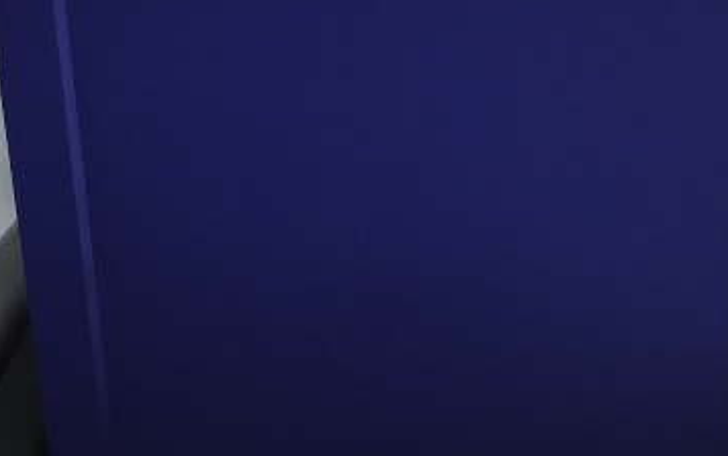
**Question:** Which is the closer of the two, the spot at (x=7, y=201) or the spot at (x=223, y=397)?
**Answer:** the spot at (x=223, y=397)

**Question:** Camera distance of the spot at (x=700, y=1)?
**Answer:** roughly 4.3 cm

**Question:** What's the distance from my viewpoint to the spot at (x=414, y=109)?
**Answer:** roughly 4.4 cm

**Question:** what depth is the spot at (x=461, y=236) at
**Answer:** roughly 4.6 cm

